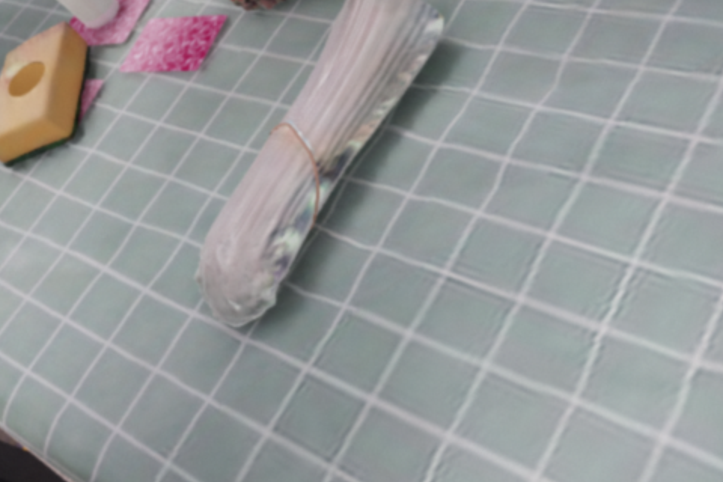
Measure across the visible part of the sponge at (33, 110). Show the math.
Physical span ~ 11.4 cm
Edge pixels: (23, 161), (51, 27)
Span in pixels = sqrt((51 - 23)**2 + (161 - 27)**2) = 137 px
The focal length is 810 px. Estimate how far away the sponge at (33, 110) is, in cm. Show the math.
Distance = focal length * physical span / span in pixels = 810 * 11.4 / 137 = 67.4 cm
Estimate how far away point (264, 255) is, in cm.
44.3
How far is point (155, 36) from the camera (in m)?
0.657
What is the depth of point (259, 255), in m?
0.442
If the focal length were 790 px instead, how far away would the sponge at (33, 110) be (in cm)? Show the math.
Distance = focal length * physical span / span in pixels = 790 * 11.4 / 137 = 65.7 cm
